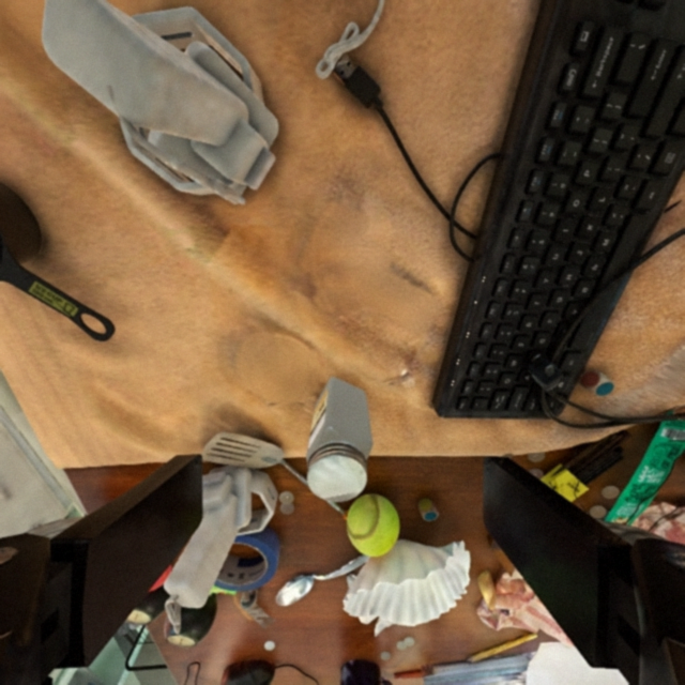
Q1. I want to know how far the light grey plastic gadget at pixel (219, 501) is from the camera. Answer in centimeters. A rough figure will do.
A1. approx. 29 cm

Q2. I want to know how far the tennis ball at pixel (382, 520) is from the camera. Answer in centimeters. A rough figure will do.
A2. approx. 31 cm

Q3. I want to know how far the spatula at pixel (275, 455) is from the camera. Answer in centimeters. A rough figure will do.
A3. approx. 32 cm

